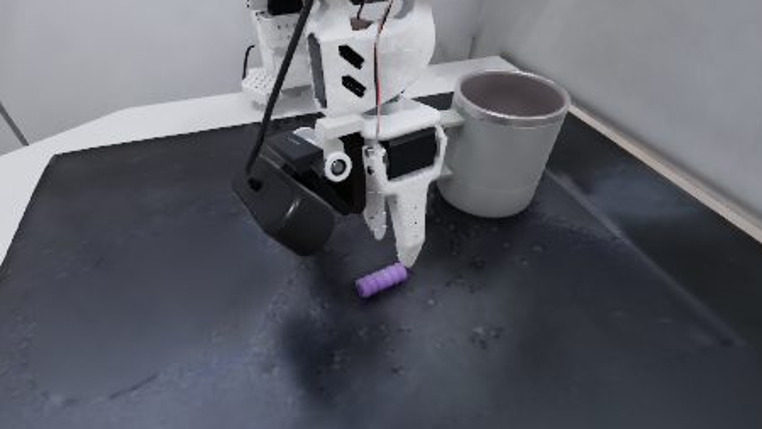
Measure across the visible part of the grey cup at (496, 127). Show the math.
Actual size ≈ 12.9 cm
Edges: (463, 210), (520, 71)
Size in pixels = sqrt((520 - 463)^2 + (210 - 71)^2) = 150 px
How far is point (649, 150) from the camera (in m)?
0.41
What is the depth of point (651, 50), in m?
0.39
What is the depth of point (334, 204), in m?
0.21
